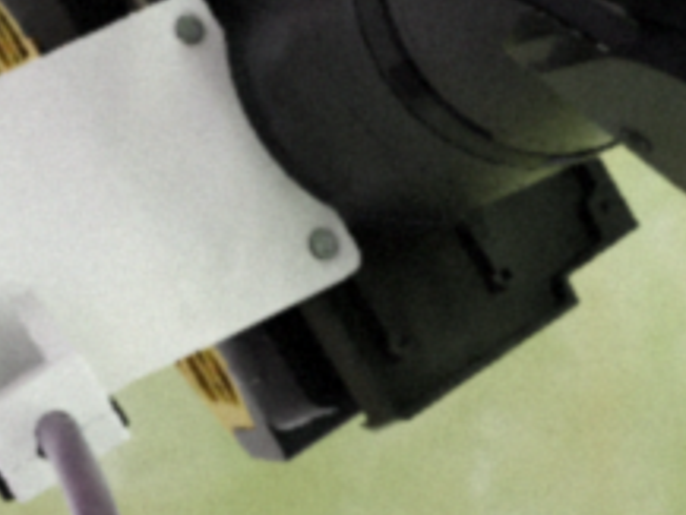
The depth of pixel (649, 140) is one hundred seventeen centimetres.
Pixel (371, 317) has a depth from the camera of one hundred thirty centimetres.
Measured in 3D, the distance from pixel (456, 118) to pixel (655, 96) is ten centimetres.
The real-world distance between pixel (292, 260) and pixel (371, 317) is approximately two centimetres.
